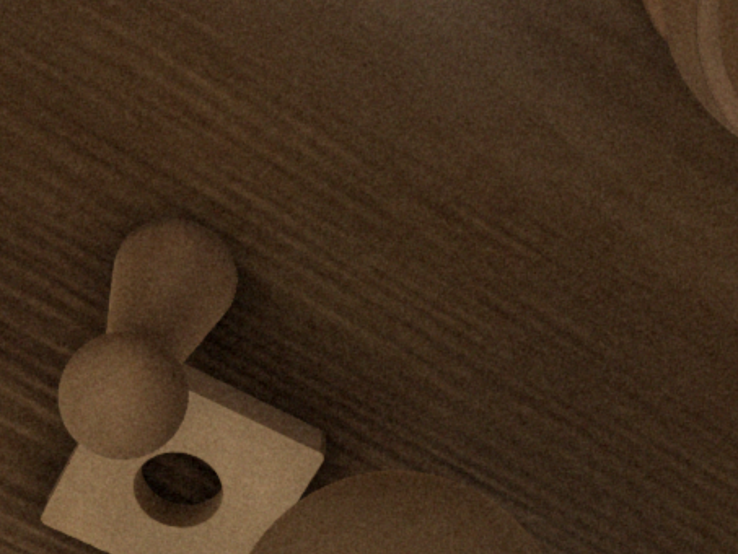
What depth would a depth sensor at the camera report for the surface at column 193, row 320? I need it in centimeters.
20.7 cm
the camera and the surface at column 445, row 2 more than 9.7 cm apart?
yes
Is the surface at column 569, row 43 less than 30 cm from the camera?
yes
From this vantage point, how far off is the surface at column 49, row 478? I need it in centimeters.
25.0 cm
